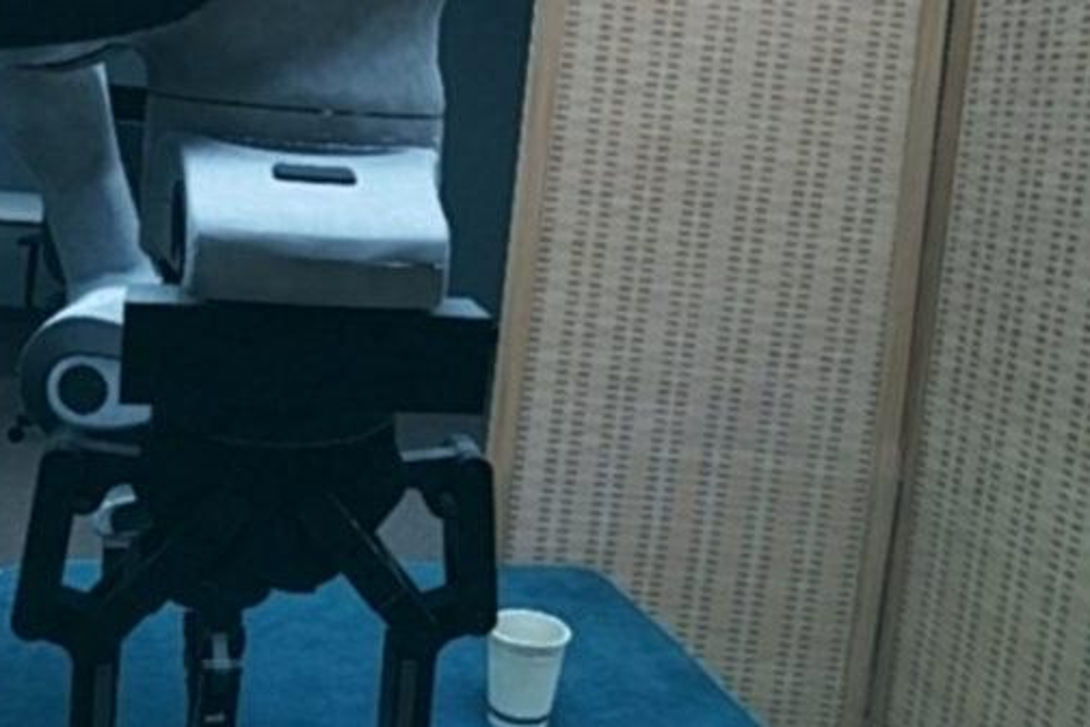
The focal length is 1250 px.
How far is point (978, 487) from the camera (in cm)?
135.2
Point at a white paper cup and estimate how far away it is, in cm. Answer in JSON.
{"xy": [515, 689], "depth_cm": 105.5}
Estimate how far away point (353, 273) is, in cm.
29.3
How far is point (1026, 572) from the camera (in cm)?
127.3
